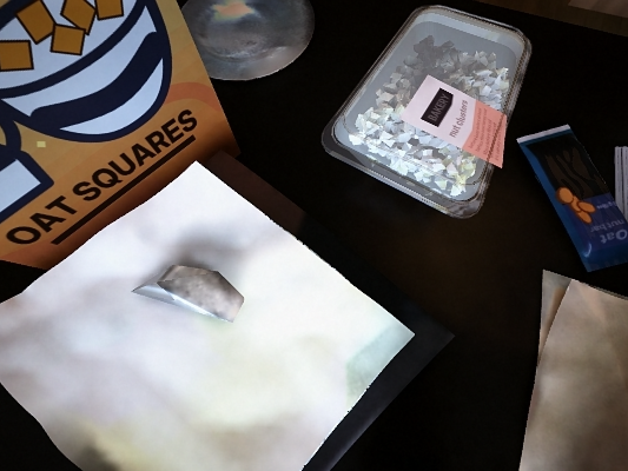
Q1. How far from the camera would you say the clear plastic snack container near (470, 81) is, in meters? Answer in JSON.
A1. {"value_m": 0.250}

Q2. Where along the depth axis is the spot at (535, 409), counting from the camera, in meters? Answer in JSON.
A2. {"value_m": 0.241}

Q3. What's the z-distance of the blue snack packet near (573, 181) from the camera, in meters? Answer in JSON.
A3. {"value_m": 0.286}

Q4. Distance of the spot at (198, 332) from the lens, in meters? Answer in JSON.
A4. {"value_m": 0.187}

